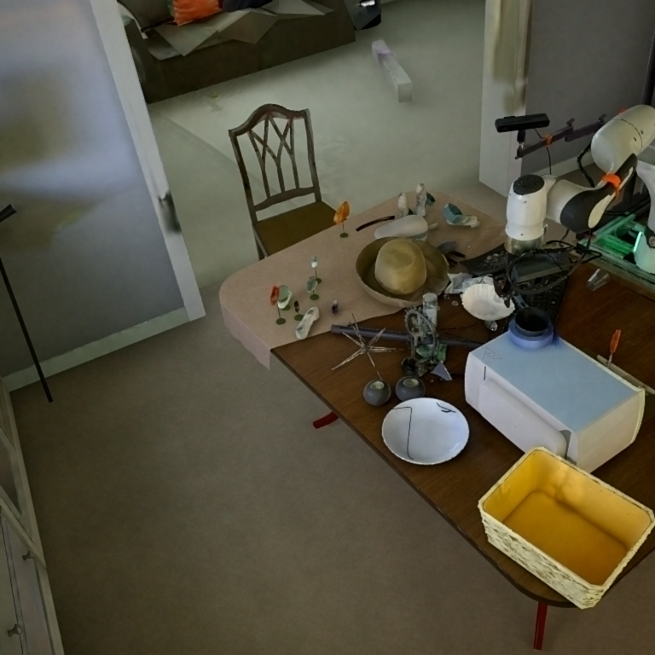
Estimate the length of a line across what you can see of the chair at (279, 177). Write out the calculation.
Real size ≈ 37.1 cm
Edges: (244, 186), (316, 169)
Size in the image = √((316 - 244)² + (186 - 169)²) = 74 px
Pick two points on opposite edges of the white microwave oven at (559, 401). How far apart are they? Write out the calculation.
Real size ≈ 42.4 cm
Edges: (476, 348), (628, 446)
Size in the image = √((628 - 476)² + (446 - 348)²) = 181 px
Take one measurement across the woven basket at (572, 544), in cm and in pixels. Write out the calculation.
Real size ≈ 25.0 cm
Edges: (527, 568), (594, 475)
Size in the image = √((594 - 527)² + (568 - 475)²) = 115 px
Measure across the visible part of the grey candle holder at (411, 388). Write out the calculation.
Real size ≈ 7.8 cm
Edges: (395, 391), (423, 385)
Size in the image = √((423 - 395)² + (391 - 385)²) = 29 px
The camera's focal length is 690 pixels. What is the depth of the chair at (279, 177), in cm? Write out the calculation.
Depth = focal length × real size / size in the image = 690 × 37.1 / 74 = 345.9 cm
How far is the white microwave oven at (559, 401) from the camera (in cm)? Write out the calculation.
Depth = focal length × real size / size in the image = 690 × 42.4 / 181 = 161.6 cm
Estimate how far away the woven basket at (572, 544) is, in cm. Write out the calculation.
Depth = focal length × real size / size in the image = 690 × 25.0 / 115 = 150.0 cm
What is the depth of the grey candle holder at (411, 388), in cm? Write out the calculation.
Depth = focal length × real size / size in the image = 690 × 7.8 / 29 = 185.6 cm
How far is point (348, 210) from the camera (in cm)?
250.8
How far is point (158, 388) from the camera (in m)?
3.175
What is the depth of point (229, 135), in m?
3.104
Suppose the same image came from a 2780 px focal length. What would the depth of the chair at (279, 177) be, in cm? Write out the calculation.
Depth = focal length × real size / size in the image = 2780 × 37.1 / 74 = 1393.8 cm
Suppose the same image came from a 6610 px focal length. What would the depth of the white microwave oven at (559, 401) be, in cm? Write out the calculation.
Depth = focal length × real size / size in the image = 6610 × 42.4 / 181 = 1548.4 cm
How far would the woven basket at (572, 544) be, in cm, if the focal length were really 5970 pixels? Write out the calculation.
Depth = focal length × real size / size in the image = 5970 × 25.0 / 115 = 1297.8 cm
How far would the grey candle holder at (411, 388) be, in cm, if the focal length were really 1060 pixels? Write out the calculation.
Depth = focal length × real size / size in the image = 1060 × 7.8 / 29 = 285.1 cm
